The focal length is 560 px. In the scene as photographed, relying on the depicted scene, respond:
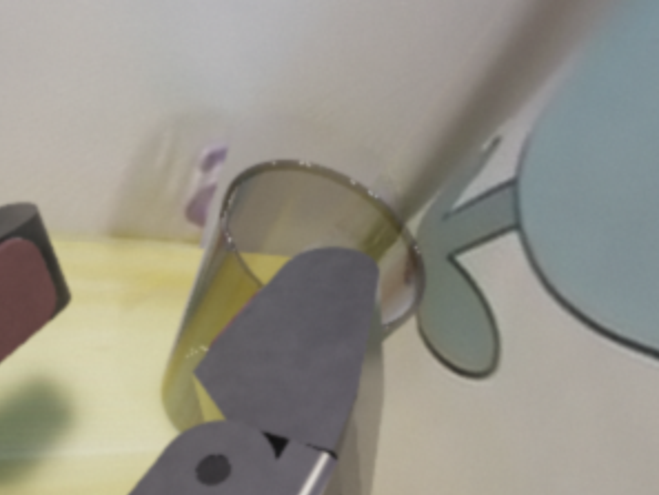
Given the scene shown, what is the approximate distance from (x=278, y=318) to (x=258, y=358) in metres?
0.01

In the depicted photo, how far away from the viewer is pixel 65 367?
26.7cm

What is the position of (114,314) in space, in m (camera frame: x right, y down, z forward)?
(-0.121, 0.038, 0.299)

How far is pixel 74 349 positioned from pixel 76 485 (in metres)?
0.07

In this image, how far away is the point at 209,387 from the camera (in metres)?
0.09

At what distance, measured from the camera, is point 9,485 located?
0.22 m

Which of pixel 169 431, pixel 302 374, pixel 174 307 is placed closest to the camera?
pixel 302 374

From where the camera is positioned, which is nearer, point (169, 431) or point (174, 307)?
point (169, 431)

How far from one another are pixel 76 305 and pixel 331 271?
8.89 inches

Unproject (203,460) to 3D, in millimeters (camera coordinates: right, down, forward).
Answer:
(-18, 30, 76)

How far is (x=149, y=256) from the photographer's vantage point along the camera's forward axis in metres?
0.34

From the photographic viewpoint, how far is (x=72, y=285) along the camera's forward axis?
0.976 ft

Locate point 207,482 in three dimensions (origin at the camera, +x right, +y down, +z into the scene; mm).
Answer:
(-16, 32, 73)

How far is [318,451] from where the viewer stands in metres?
0.08

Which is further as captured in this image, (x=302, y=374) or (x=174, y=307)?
(x=174, y=307)

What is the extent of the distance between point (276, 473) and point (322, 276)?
4.8 centimetres

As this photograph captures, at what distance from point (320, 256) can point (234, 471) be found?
56 mm

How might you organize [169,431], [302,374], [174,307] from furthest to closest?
[174,307] > [169,431] > [302,374]

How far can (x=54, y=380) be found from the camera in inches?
10.23

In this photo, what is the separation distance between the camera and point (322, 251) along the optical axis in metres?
0.12

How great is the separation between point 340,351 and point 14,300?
104 mm

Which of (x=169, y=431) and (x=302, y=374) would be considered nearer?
(x=302, y=374)

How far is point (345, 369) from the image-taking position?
9.2 cm
